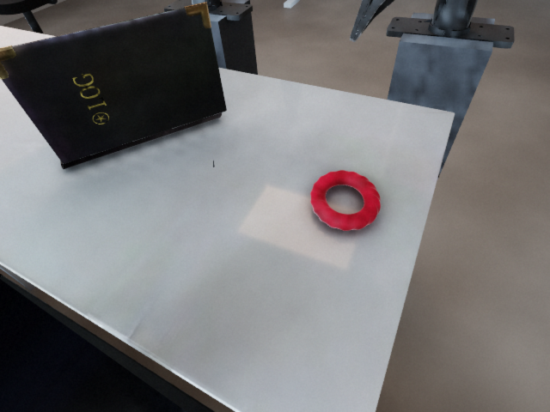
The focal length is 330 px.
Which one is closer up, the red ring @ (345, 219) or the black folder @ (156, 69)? the red ring
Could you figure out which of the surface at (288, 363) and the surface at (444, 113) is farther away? the surface at (444, 113)
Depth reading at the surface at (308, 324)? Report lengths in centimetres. 27.3 centimetres
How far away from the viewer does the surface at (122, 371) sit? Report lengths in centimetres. 27.9 centimetres
